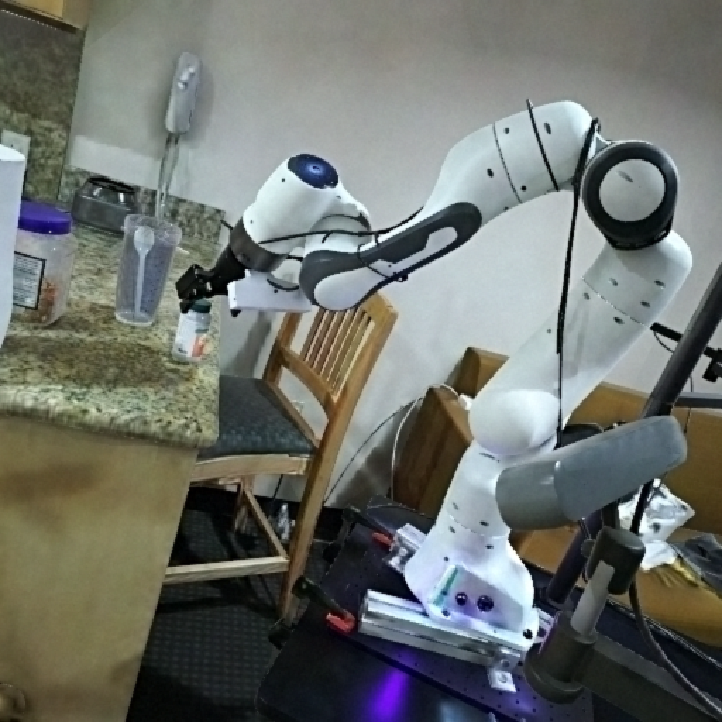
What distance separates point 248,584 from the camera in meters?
2.09 metres.

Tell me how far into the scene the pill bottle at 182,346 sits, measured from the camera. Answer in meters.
1.11 metres.

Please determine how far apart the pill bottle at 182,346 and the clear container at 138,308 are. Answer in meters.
0.13 metres.

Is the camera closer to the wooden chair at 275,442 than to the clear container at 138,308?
No.

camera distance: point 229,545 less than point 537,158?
No.

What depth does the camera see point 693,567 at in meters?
2.18 metres.

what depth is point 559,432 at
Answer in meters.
0.86 metres.

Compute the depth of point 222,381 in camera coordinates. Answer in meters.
1.88 metres.

